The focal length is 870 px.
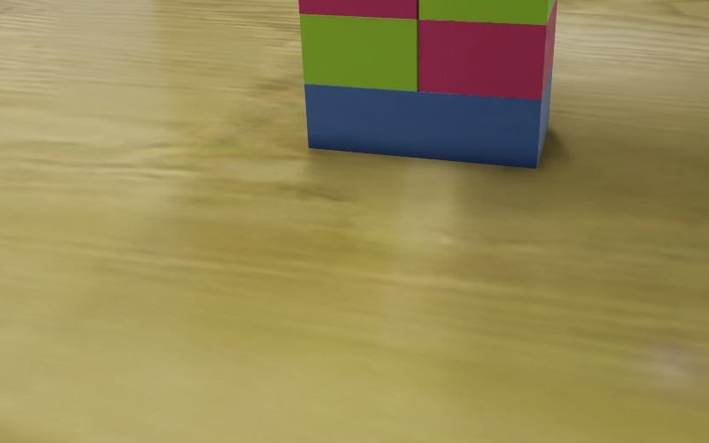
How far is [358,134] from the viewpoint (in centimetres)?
23.7

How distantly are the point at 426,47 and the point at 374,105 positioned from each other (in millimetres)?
22

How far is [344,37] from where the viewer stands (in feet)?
0.74

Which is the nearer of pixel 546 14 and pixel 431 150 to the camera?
pixel 546 14

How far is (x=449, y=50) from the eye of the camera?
0.717 ft

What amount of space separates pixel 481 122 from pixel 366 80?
0.03 metres

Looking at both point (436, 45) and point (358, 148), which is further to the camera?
point (358, 148)

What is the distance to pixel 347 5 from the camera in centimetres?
22.1

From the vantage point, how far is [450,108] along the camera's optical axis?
0.741 feet

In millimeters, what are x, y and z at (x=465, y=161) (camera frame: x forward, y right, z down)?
(232, 30, -16)

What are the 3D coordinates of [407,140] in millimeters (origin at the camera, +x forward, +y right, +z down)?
(234, 14, -22)

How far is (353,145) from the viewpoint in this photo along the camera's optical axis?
0.24 metres

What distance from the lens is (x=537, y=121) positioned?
0.22m

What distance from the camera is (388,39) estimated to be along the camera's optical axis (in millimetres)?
222
